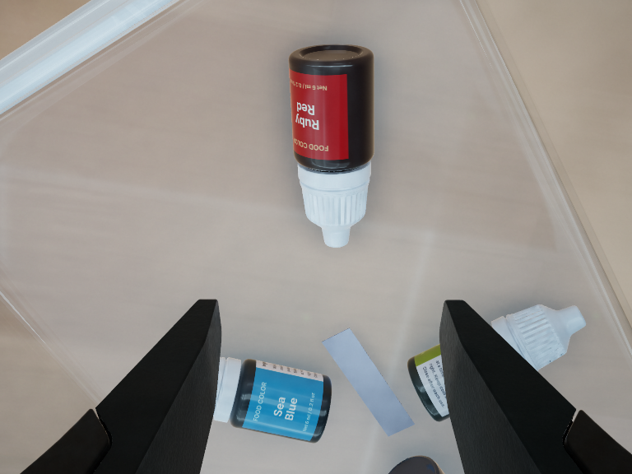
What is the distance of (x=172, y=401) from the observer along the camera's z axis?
0.102 m

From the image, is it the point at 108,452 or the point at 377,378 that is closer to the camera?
the point at 108,452

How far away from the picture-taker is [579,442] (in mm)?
93

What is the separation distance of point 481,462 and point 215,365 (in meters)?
0.047

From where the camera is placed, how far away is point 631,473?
8.7cm

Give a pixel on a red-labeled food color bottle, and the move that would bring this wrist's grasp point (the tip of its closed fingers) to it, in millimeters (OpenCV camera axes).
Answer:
(327, 84), offset (0, -45, 22)

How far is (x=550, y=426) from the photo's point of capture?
97mm

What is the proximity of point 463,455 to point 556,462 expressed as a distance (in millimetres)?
33

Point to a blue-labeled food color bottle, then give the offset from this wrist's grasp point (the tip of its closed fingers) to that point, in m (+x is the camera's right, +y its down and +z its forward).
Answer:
(251, 383), offset (-0.020, 0.026, 0.061)

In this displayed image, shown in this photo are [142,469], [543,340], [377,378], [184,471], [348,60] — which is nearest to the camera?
[142,469]

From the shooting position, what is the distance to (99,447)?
92 mm

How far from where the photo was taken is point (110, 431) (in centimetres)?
9.6

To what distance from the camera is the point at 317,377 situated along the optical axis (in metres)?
0.203

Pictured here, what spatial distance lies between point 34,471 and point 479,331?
2.72 inches

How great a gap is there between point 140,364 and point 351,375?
0.111m

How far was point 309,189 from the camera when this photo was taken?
0.171 m

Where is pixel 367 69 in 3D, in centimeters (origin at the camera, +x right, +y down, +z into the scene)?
(1.1, -3.6, 15.9)

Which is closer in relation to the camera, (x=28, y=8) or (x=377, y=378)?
(x=28, y=8)

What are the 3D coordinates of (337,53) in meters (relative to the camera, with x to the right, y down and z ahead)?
(0.005, -0.041, 0.165)
